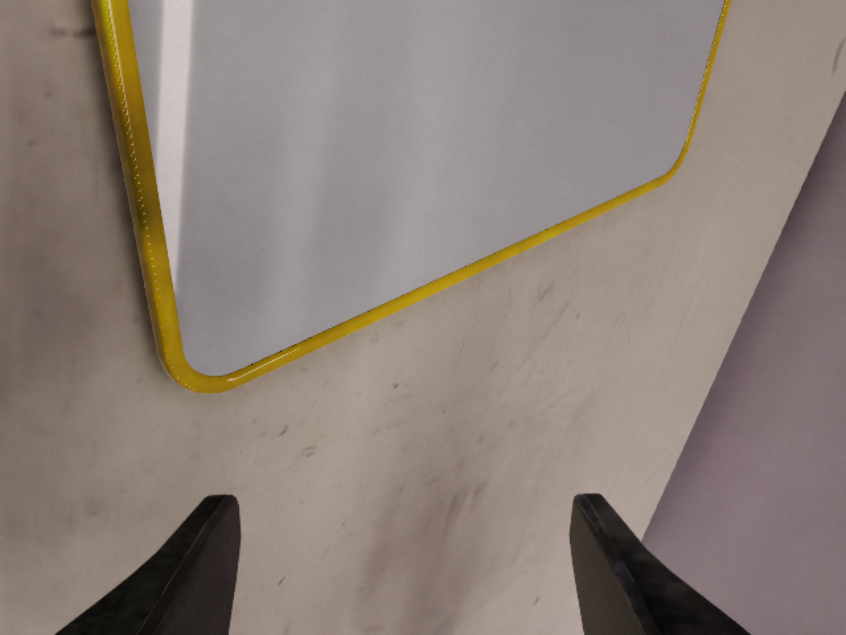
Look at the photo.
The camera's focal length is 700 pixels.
Say how the jaws should travel, in their own frame, to arrive at pixel <111, 130>. Answer: Move the gripper 6.8 cm to the left, 9.6 cm up and 1.8 cm forward.
How far ahead along the tool axis is pixel <21, 508> from the TCP? Answer: 2.1 cm forward.
For alignment with pixel <272, 290>, would you move the gripper left or right? Answer: Left, no doubt.
